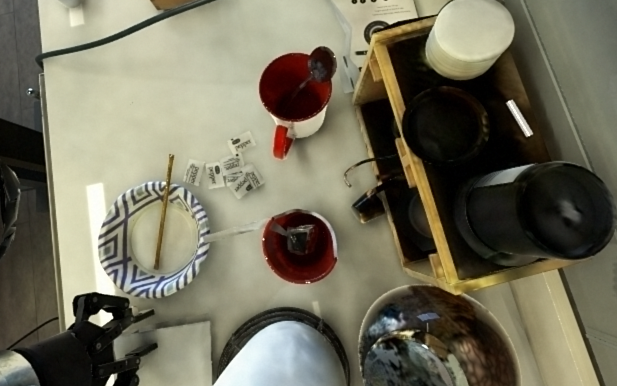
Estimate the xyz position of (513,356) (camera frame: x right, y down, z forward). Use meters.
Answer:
(0.196, 0.155, 0.384)

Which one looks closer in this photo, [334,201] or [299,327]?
[299,327]

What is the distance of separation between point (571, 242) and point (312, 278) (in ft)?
0.806

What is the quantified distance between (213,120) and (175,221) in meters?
0.158

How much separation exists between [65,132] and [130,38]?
0.179 metres

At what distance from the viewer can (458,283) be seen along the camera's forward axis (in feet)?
1.099

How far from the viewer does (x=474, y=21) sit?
1.025 feet

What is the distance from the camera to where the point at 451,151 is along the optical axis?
339mm

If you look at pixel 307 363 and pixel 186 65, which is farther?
pixel 186 65

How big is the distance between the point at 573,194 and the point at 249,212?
15.16 inches

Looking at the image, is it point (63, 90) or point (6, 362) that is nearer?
point (6, 362)

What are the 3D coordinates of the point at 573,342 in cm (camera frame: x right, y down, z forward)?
(28.2, 15.7, 42.5)

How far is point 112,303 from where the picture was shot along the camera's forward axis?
44.9 cm

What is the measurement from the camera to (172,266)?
1.754 ft

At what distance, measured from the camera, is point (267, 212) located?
1.769 ft

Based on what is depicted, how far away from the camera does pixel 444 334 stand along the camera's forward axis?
1.211 feet

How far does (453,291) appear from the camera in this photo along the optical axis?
1.106 ft
